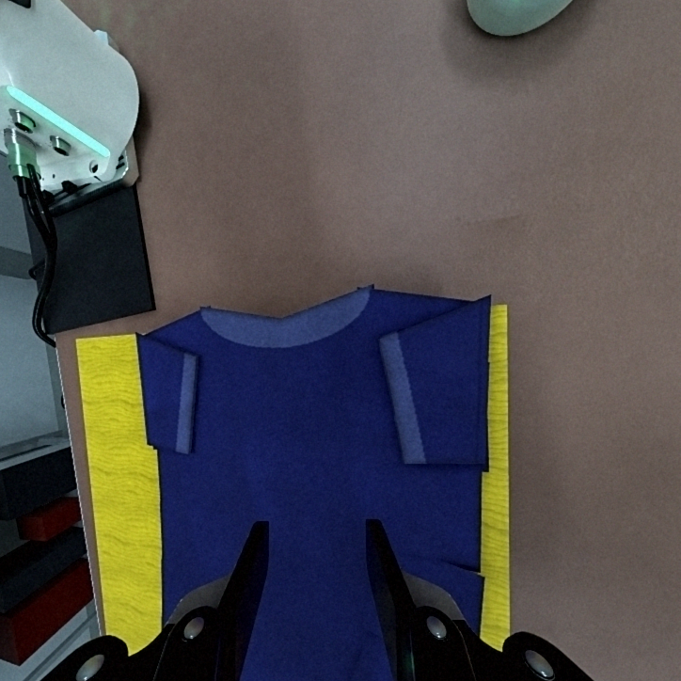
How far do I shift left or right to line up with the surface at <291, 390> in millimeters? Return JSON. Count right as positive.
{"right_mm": -23}
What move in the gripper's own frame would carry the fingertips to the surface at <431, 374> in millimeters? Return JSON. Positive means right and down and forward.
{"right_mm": 80, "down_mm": -72, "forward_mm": 52}
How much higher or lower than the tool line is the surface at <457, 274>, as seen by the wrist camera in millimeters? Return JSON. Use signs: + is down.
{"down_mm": -176}
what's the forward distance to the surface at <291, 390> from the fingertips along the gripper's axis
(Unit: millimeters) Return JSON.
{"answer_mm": 82}
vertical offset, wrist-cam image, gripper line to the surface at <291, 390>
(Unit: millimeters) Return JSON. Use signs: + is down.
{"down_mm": -58}
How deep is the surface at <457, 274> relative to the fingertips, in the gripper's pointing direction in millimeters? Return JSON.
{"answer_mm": 115}
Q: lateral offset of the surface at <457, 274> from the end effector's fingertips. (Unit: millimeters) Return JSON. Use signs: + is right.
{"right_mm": 144}
